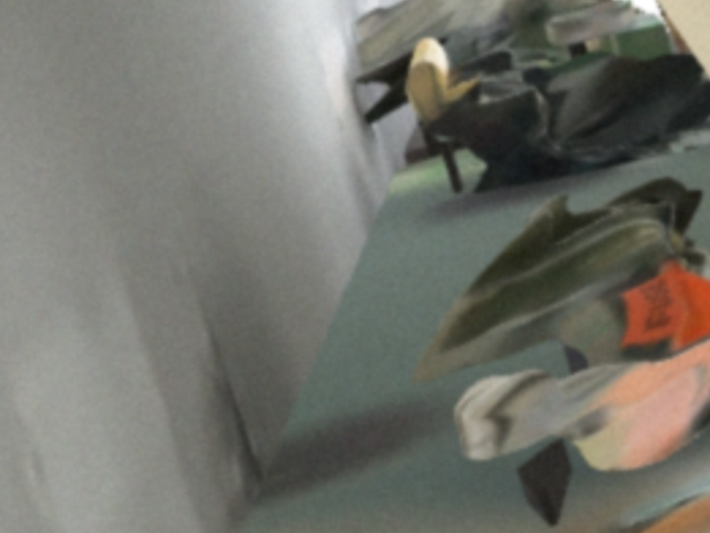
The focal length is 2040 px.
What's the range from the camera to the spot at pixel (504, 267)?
It's about 114.8 cm away.
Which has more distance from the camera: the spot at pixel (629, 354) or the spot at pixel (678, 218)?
Farther: the spot at pixel (678, 218)
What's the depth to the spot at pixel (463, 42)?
I'd estimate 192.7 cm.
